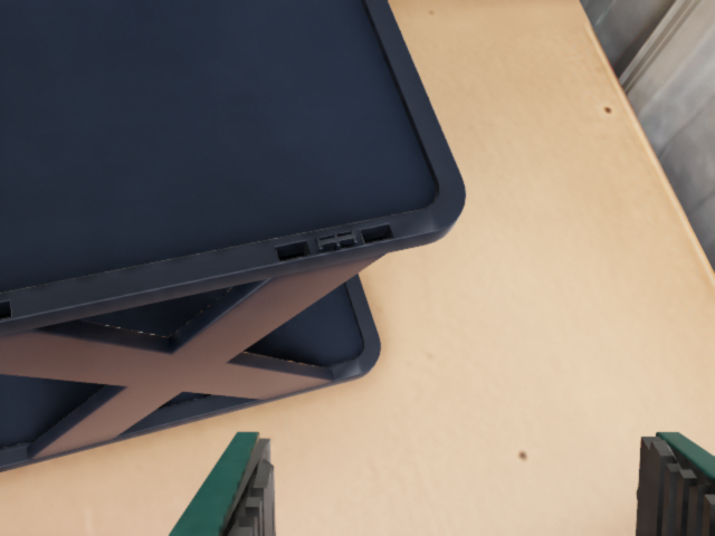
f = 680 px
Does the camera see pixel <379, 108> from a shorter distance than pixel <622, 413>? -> Yes
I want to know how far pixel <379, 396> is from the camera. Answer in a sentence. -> That's 37.2cm.
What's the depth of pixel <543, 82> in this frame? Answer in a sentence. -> It's roughly 49.0cm from the lens.
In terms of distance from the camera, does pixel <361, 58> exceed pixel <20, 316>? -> Yes
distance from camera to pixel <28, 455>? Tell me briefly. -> Looks like 32.4cm.
